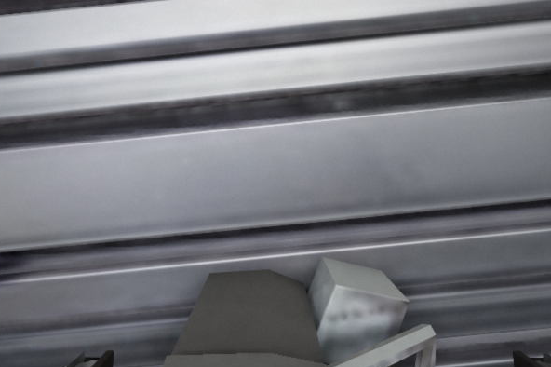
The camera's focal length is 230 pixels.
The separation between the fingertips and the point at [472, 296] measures 55mm.
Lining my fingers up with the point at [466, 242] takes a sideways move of 51mm to the right.
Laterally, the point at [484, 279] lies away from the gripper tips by 58mm to the right.
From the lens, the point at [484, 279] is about 71mm away.
